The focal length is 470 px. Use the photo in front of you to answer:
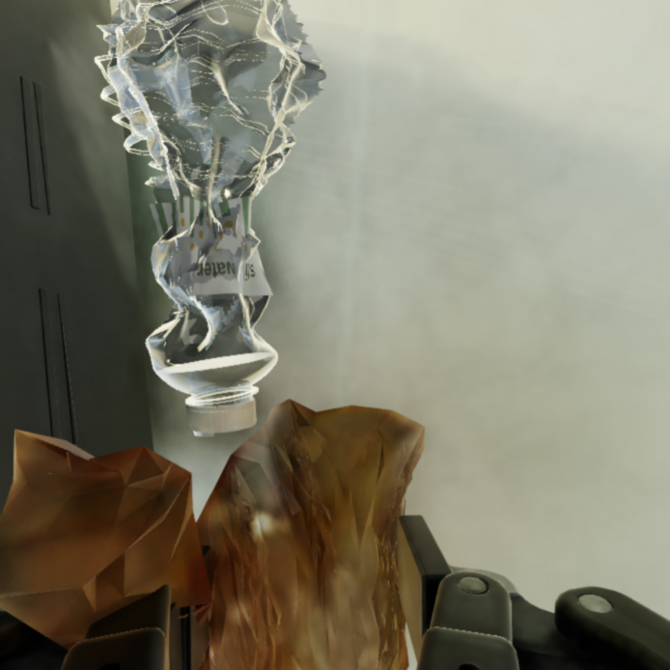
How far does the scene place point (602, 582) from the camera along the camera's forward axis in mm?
181

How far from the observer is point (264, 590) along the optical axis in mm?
107

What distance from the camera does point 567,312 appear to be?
183mm

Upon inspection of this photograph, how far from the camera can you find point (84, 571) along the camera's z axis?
64 mm

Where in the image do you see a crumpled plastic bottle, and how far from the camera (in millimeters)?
(235, 53), 160 millimeters

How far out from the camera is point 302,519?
11.4 centimetres

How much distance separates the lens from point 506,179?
0.615 feet

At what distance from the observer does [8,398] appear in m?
0.137

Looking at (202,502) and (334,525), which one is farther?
(202,502)

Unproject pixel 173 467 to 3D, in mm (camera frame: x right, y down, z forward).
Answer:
(-26, 22, 75)

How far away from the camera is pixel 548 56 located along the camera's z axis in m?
0.183

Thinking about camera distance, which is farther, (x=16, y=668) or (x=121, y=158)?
(x=121, y=158)

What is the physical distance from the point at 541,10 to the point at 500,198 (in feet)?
0.236

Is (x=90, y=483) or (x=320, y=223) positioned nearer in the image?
(x=90, y=483)

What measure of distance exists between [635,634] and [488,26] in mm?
205

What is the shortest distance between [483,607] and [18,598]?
67 mm

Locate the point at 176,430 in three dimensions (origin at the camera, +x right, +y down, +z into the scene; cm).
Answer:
(-7.6, 4.6, 22.3)

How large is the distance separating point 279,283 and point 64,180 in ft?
0.293
